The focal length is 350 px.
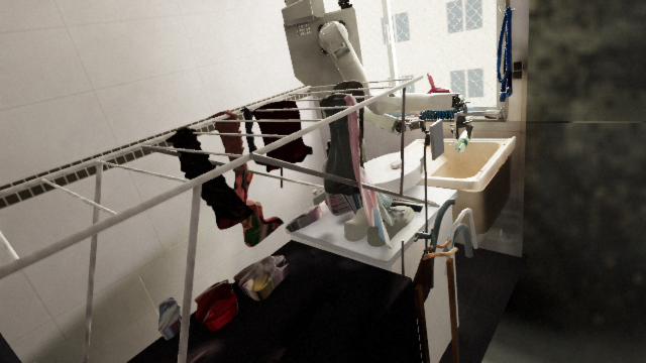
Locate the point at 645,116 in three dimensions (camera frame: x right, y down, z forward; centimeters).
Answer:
(155.3, -31.4, 166.7)

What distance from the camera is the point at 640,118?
66.20 inches

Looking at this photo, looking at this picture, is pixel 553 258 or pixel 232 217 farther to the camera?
pixel 553 258

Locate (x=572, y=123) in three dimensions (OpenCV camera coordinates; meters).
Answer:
(1.328, -0.309, 1.840)

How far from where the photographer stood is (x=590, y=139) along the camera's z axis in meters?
1.818

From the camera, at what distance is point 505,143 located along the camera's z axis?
6.055ft

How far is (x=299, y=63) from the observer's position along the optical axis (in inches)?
74.28

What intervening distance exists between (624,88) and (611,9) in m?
0.374

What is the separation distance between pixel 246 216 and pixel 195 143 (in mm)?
327

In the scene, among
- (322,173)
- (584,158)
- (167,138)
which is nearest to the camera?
(322,173)

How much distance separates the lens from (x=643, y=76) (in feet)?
5.294

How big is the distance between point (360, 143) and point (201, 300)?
797 mm

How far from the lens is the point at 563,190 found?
200.0 cm

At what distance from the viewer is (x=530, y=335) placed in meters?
2.540

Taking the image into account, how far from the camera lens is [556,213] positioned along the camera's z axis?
2.077m

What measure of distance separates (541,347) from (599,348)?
0.361 metres

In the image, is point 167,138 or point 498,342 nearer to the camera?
point 167,138
